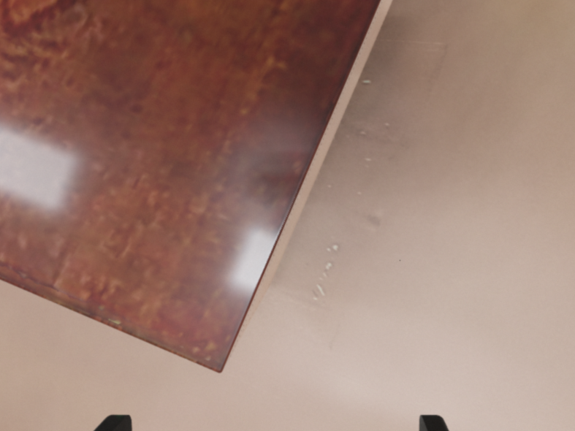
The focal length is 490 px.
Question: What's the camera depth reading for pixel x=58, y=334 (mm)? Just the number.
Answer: 480

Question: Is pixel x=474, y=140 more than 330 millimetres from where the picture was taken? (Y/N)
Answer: Y

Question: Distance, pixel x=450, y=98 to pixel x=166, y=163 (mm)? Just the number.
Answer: 288

